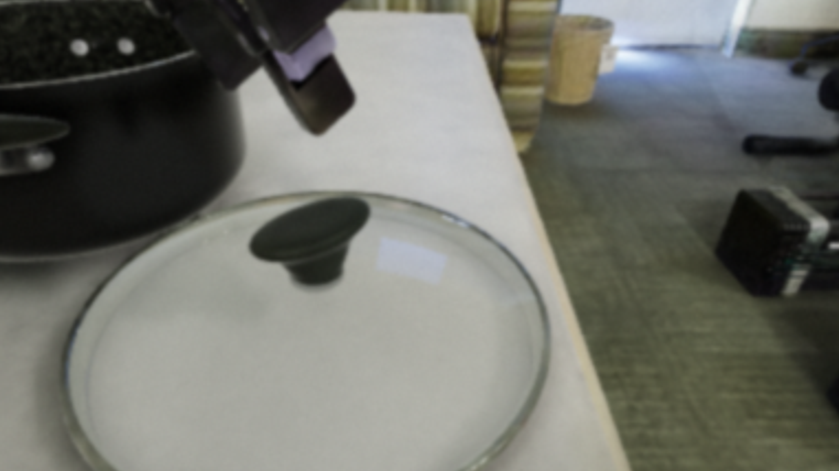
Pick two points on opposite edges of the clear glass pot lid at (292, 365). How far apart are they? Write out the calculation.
Real size ≈ 21.8 cm
Edges: (59, 365), (550, 365)
Size in pixels = 550 - 59 = 491 px
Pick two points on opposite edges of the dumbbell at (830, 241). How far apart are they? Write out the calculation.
Real size ≈ 19.0 cm
Edges: (830, 189), (830, 290)
Size in pixels = 290 - 189 = 101 px
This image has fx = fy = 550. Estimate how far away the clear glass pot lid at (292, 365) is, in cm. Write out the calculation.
Depth = focal length × real size / size in pixels = 550 × 21.8 / 491 = 24.4 cm
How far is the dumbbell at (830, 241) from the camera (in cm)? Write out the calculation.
Depth = focal length × real size / size in pixels = 550 × 19.0 / 101 = 103.5 cm
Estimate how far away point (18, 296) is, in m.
0.303
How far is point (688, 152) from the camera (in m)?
1.557
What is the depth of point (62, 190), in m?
0.294
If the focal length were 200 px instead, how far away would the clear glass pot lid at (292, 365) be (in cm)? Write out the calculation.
Depth = focal length × real size / size in pixels = 200 × 21.8 / 491 = 8.9 cm
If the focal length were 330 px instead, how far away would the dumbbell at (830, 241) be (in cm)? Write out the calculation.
Depth = focal length × real size / size in pixels = 330 × 19.0 / 101 = 62.1 cm
